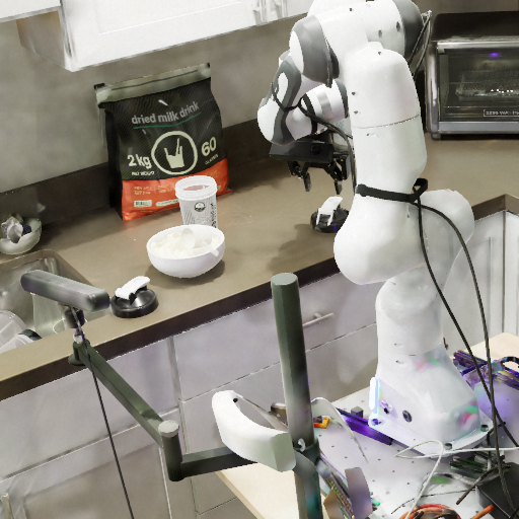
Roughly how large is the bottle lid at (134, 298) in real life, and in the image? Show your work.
Physical span ~ 9.6 cm
Opposite edges: (110, 309), (153, 290)
Span in pixels = sqrt((153 - 110)**2 + (309 - 290)**2) = 47 px
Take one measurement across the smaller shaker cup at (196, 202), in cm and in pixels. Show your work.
Physical span ~ 8.0 cm
Opposite edges: (179, 202), (215, 202)
Span in pixels = 215 - 179 = 36 px
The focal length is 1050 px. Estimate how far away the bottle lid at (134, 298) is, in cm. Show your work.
Depth = focal length * physical span / span in pixels = 1050 * 9.6 / 47 = 214.5 cm
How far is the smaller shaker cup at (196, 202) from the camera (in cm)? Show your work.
Depth = focal length * physical span / span in pixels = 1050 * 8.0 / 36 = 233.3 cm
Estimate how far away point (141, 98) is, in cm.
245.4
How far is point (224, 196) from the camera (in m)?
2.60
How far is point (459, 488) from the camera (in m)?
1.68
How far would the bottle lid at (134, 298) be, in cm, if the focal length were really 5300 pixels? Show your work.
Depth = focal length * physical span / span in pixels = 5300 * 9.6 / 47 = 1082.6 cm
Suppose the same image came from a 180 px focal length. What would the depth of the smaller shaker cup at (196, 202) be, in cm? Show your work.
Depth = focal length * physical span / span in pixels = 180 * 8.0 / 36 = 40.0 cm
